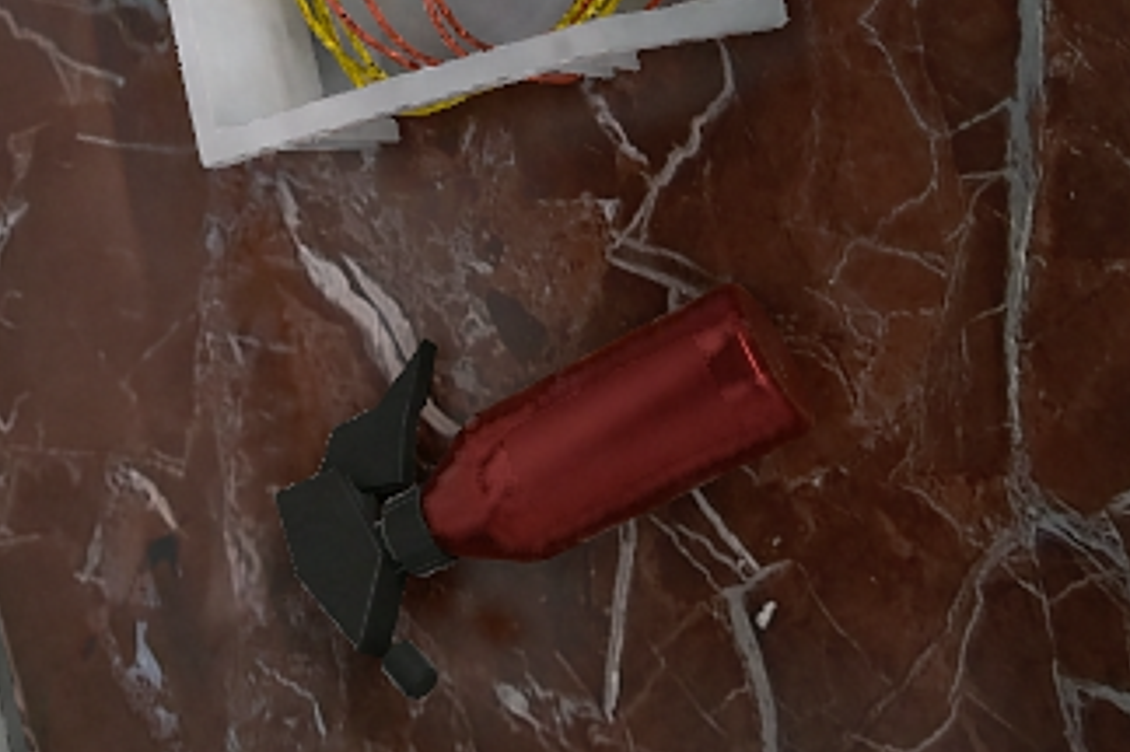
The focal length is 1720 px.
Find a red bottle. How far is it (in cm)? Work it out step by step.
Position in the image: (620, 403)
Edge pixels: (427, 528), (786, 349)
Apparent span = √((786 - 427)² + (528 - 349)²) = 401 px
True span ≈ 12.5 cm
Depth = focal length · true span / apparent span = 1720 · 12.5 / 401 = 53.6 cm
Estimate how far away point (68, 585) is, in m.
0.644
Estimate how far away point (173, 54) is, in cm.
63.9
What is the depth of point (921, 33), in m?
0.531
